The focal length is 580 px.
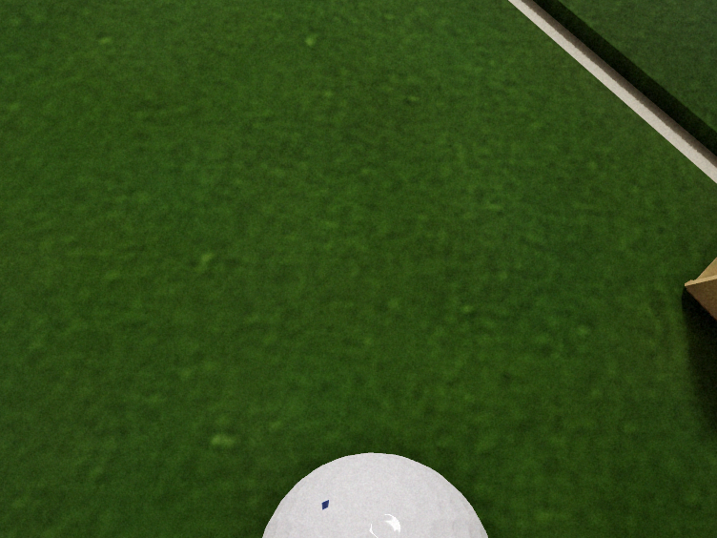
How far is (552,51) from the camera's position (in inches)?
7.21

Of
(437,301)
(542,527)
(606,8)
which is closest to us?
(542,527)

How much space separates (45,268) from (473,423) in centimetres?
11.6

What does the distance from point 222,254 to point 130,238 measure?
0.084 ft

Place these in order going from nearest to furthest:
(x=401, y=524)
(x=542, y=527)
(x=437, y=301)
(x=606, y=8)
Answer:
(x=401, y=524) → (x=542, y=527) → (x=437, y=301) → (x=606, y=8)

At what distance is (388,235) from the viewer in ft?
0.51

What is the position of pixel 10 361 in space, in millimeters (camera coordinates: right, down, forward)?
(-86, 23, 142)

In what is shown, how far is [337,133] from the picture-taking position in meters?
0.17

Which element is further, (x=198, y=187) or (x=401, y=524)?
(x=198, y=187)

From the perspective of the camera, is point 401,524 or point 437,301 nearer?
point 401,524

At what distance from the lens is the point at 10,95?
0.577ft

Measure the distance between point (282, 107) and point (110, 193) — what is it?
55mm

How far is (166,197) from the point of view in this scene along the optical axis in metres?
0.16

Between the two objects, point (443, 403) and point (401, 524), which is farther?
point (443, 403)

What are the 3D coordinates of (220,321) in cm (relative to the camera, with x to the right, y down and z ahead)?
(-3.5, 1.3, 14.6)

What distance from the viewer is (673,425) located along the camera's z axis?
0.14 m

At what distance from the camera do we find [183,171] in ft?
0.54

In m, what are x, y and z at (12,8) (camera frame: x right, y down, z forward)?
(-0.112, -0.085, 0.191)

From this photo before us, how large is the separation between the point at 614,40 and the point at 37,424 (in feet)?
0.64

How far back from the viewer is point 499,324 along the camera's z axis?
0.15 metres

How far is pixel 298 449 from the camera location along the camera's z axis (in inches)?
5.23

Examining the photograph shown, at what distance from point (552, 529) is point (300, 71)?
14.2 centimetres
